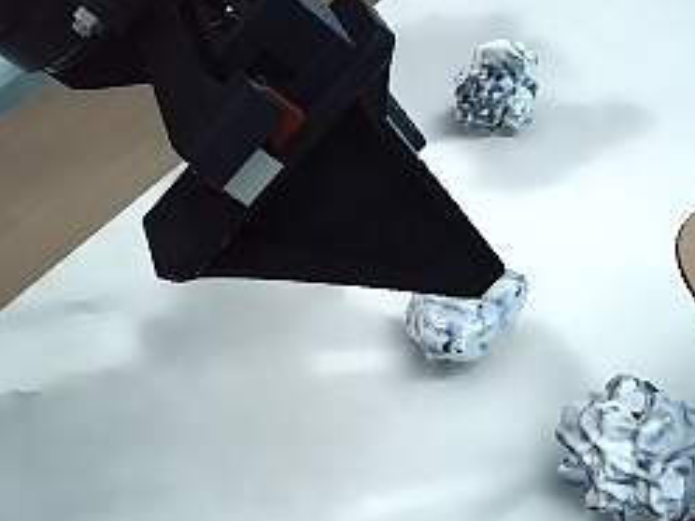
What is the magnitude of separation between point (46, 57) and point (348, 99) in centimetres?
6.7

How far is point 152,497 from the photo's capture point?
0.372 m

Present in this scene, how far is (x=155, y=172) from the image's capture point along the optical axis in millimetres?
2178

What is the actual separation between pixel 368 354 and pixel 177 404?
54 millimetres

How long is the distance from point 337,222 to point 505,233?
0.543ft

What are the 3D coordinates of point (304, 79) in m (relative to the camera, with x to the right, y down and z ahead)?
(-0.008, -0.032, 0.277)

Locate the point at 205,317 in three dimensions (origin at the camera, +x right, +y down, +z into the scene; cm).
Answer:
(-4.0, 1.6, 44.1)

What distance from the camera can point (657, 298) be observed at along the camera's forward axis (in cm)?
44.7

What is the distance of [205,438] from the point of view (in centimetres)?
39.2

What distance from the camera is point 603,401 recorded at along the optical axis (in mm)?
354

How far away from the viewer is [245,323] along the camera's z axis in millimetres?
438

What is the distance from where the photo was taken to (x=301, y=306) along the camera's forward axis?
44.6cm

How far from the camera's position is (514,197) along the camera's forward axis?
50.1cm

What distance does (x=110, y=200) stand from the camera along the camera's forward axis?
6.914 ft

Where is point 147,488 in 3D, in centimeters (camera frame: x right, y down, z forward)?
(-4.8, 5.5, 37.5)
